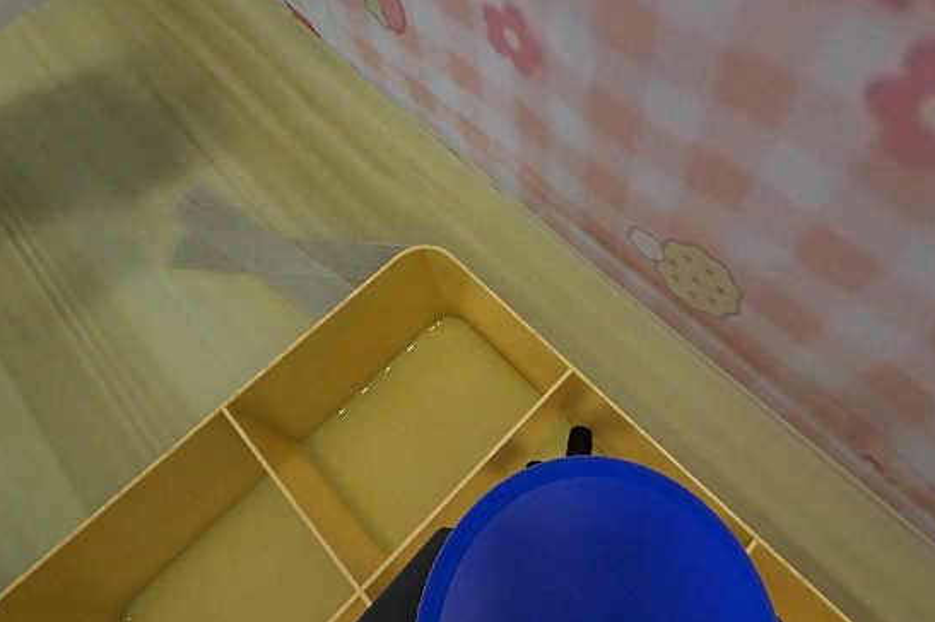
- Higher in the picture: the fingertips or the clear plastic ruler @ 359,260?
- In the picture, the clear plastic ruler @ 359,260 appears higher than the fingertips.
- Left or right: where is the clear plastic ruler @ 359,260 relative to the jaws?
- It's left for the clear plastic ruler @ 359,260.
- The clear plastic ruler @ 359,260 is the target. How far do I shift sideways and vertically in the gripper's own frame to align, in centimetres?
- In gripper coordinates, pointing the fingers straight at the clear plastic ruler @ 359,260 calls for a shift of 11.7 centimetres to the left and 3.8 centimetres down.
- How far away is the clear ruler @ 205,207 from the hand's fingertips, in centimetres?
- It's 35.0 centimetres.
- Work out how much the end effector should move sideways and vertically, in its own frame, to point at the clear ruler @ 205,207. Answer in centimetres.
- Go 22.1 centimetres to the left and 1.5 centimetres down.
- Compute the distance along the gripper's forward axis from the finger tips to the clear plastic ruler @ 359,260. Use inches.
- 9.6 inches ahead.
